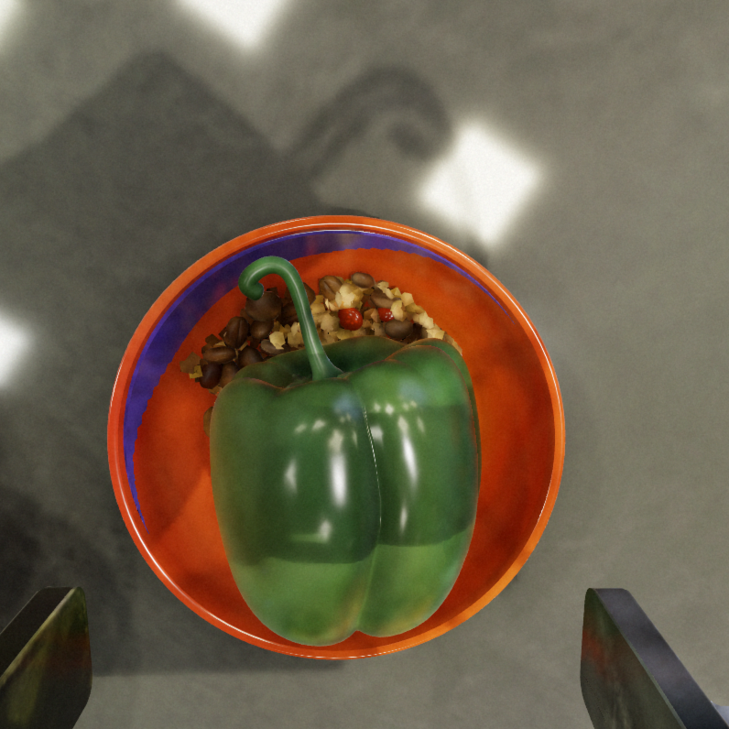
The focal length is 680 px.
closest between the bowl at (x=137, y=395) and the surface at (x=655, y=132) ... the bowl at (x=137, y=395)
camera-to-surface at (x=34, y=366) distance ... 0.245m
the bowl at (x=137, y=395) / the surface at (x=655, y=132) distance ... 0.198m
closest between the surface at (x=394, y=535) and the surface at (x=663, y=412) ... the surface at (x=394, y=535)
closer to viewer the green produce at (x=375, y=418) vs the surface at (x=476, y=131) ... the green produce at (x=375, y=418)
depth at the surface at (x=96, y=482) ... 0.252m
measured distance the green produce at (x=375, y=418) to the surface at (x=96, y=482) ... 0.139m
